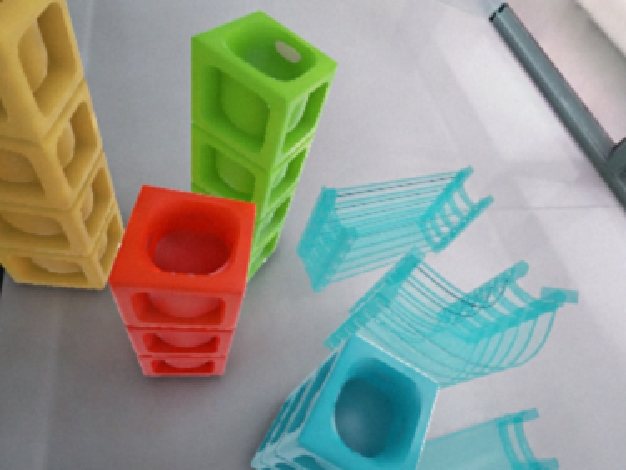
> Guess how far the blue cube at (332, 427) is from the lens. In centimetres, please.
13.2 centimetres.
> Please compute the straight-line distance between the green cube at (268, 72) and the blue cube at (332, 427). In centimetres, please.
15.1 centimetres.
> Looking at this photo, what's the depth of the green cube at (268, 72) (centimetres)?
17.5 centimetres.
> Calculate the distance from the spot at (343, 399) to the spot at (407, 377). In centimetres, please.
2.9 centimetres.
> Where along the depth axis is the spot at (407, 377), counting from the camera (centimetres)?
14.5 centimetres.
